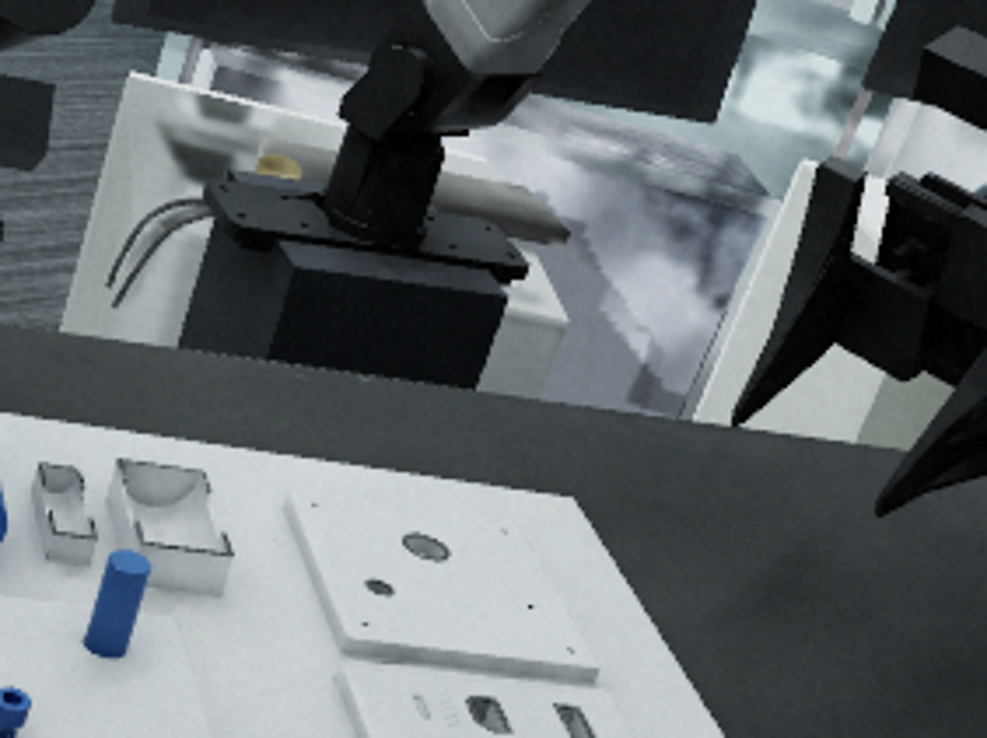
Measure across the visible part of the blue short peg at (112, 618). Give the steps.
Real span ≈ 3.9 cm
Edge pixels: (102, 656), (132, 552)
Span in the image = √((132 - 102)² + (656 - 552)²) = 108 px
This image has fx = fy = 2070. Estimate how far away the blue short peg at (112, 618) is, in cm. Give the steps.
Depth = focal length · real span / span in the image = 2070 · 3.9 / 108 = 74.8 cm
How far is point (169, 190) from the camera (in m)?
1.788
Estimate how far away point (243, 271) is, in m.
1.255
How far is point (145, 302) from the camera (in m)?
1.738
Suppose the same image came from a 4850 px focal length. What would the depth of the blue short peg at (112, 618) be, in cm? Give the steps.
Depth = focal length · real span / span in the image = 4850 · 3.9 / 108 = 175.1 cm
